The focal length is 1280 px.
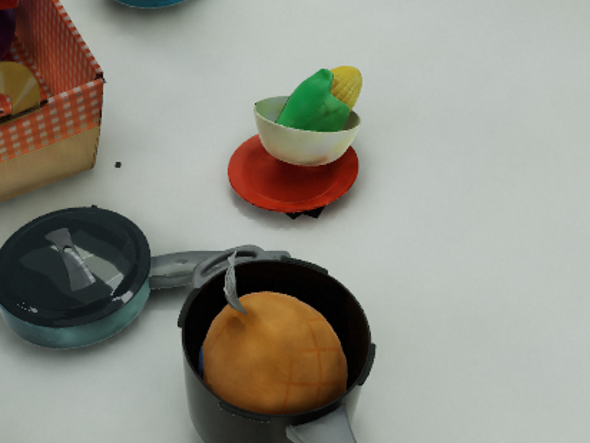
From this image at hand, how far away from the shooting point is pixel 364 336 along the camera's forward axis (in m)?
0.780

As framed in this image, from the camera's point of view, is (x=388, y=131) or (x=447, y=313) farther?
(x=388, y=131)

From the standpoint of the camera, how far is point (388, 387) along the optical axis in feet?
2.758

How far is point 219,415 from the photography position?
2.449 ft

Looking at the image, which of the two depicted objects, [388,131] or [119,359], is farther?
[388,131]

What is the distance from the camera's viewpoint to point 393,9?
1.121m

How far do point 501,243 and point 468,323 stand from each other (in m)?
0.078

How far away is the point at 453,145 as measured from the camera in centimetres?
99.6

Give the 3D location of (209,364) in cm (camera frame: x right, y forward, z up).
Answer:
(-4.9, 74.1, -8.3)

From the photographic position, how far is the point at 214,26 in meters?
1.120

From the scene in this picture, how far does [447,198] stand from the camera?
95.7 cm

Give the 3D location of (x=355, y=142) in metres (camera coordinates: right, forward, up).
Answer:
(0.048, 1.005, 0.062)

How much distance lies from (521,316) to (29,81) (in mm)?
380

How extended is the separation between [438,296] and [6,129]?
32.8 centimetres

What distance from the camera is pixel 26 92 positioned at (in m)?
0.900

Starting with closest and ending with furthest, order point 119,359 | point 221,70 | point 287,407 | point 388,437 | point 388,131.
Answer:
point 287,407, point 388,437, point 119,359, point 388,131, point 221,70

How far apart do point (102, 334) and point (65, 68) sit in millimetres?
239
